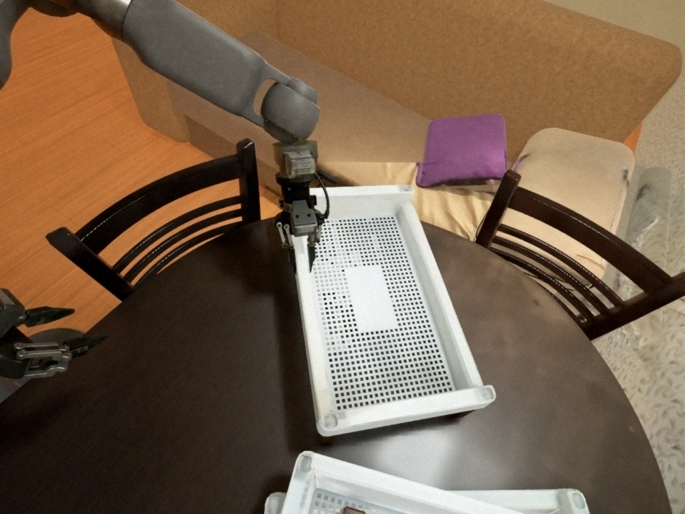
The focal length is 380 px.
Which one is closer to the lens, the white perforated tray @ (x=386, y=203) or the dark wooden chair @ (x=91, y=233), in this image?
the dark wooden chair
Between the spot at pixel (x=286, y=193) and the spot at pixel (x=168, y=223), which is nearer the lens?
the spot at pixel (x=286, y=193)
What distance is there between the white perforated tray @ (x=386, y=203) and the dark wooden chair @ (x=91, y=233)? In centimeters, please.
61.7 centimetres
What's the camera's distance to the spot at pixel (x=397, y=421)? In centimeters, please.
61.3 centimetres
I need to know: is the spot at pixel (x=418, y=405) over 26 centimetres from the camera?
yes
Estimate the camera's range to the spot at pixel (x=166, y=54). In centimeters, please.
52.5 centimetres
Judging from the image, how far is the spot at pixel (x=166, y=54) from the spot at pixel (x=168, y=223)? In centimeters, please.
42.7 centimetres
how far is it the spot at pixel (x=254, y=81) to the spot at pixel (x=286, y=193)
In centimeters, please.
18.4 centimetres
